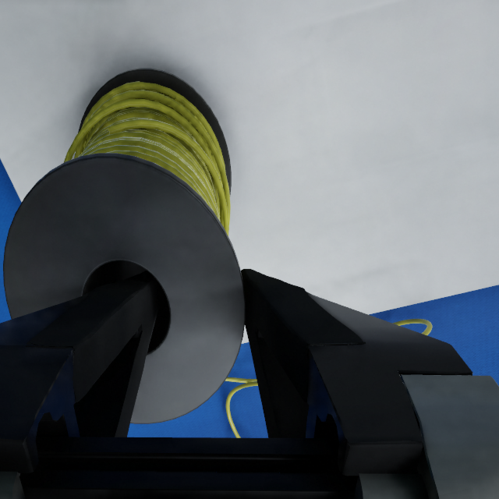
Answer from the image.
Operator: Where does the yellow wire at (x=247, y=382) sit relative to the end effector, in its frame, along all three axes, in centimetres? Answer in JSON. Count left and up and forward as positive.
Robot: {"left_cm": -2.7, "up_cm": -13.7, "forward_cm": 9.7}
